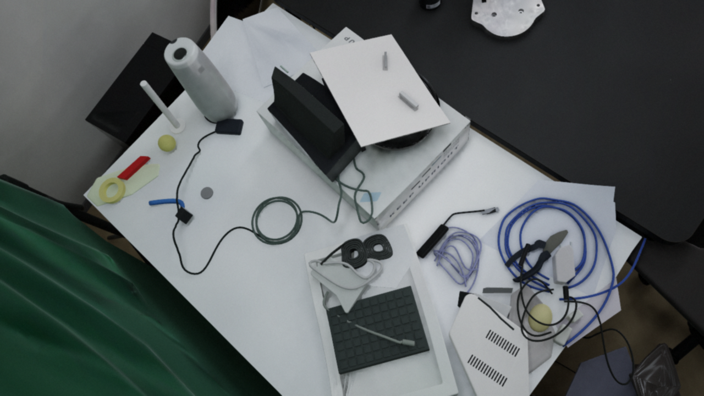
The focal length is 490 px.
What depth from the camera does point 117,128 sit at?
5.699 feet

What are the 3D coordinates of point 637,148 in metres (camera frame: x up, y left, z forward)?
(0.116, -0.672, 1.166)

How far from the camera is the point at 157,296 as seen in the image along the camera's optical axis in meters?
1.40

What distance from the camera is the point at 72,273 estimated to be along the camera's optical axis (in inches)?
41.91

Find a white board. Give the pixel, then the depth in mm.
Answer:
(385, 76), 1138 mm

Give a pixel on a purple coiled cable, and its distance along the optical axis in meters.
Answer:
[441, 249], 1.172 meters

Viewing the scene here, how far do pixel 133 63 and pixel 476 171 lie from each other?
1.33 metres

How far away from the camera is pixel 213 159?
4.464 ft

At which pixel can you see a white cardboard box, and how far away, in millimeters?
[391,197], 1125 millimeters

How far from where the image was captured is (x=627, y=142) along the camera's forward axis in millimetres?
1174

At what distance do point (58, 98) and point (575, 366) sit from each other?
2.09 m

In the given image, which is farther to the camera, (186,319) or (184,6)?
(184,6)

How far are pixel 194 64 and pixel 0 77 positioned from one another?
0.90 m

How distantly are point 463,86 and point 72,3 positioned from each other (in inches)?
54.90

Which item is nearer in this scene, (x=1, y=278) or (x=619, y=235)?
(x=1, y=278)

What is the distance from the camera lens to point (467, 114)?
4.135 ft

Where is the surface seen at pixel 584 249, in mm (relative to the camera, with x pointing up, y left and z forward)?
(-118, -529, 1123)

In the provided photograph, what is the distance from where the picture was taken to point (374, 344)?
107.0cm

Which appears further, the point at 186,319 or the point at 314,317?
the point at 186,319

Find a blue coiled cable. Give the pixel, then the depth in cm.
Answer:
(540, 207), 117.1 cm

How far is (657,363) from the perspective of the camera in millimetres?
1205
